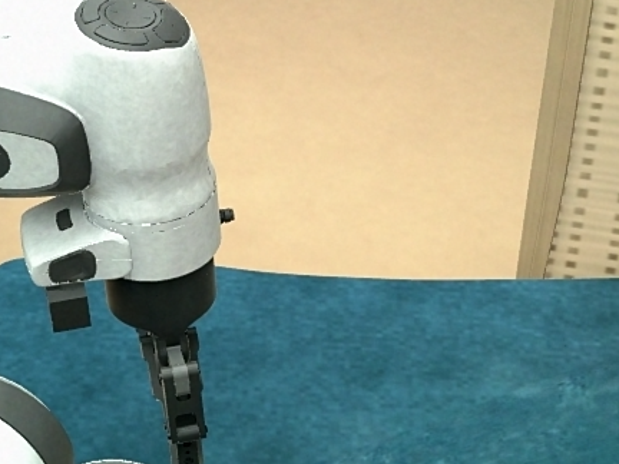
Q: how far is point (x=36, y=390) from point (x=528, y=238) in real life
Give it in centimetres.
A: About 51 centimetres.
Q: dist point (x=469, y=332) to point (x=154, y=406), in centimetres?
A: About 30 centimetres.
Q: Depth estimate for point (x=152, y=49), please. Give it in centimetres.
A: About 126 centimetres.
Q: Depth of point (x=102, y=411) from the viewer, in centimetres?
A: About 179 centimetres.
